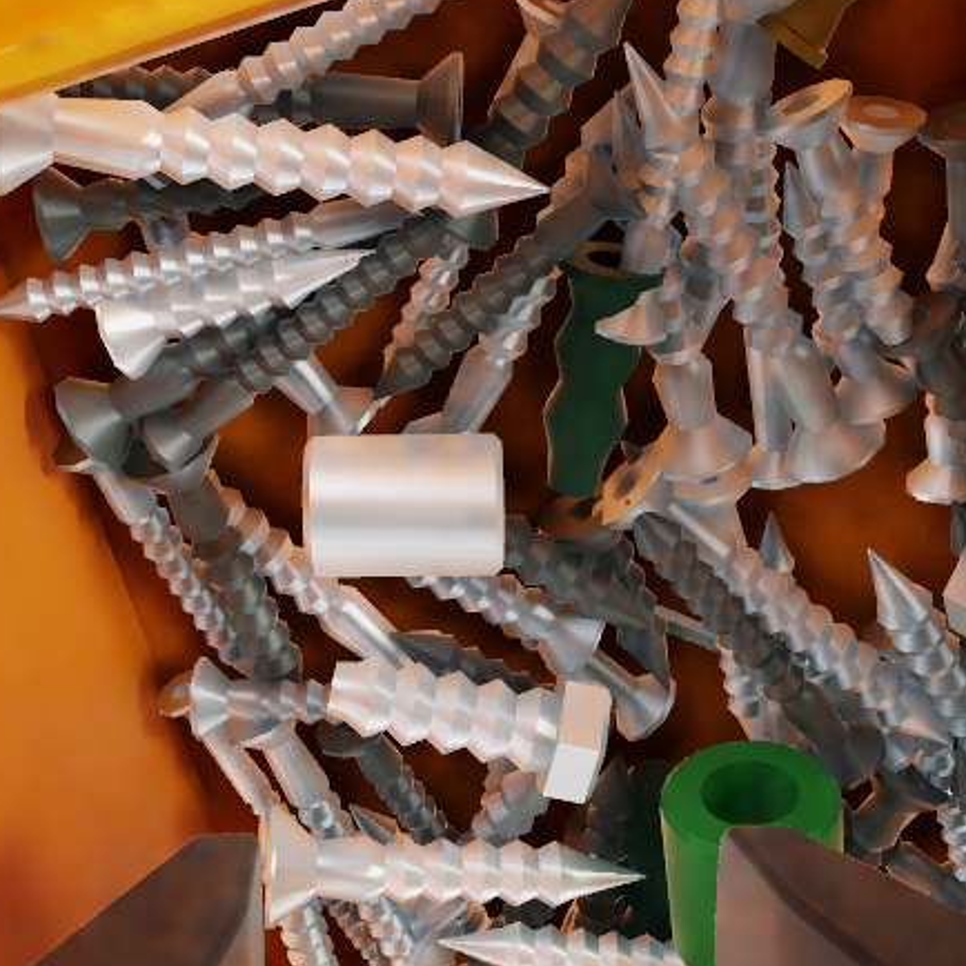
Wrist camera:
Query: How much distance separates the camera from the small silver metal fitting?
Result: about 5 inches
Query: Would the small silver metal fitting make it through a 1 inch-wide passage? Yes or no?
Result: yes
